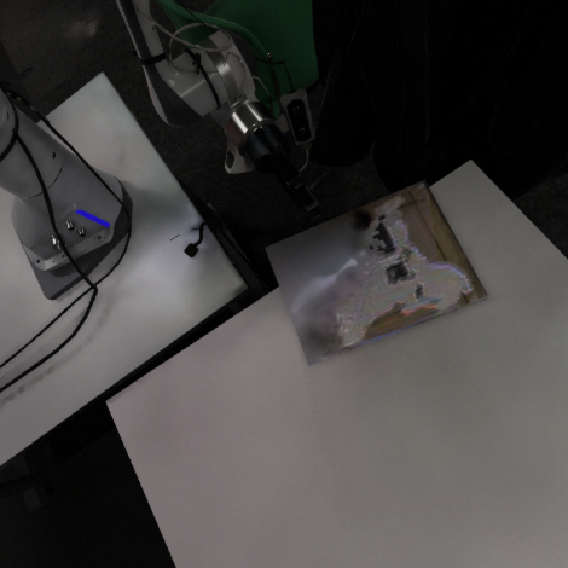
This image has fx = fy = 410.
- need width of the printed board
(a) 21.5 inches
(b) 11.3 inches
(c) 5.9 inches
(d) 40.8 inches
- (b)
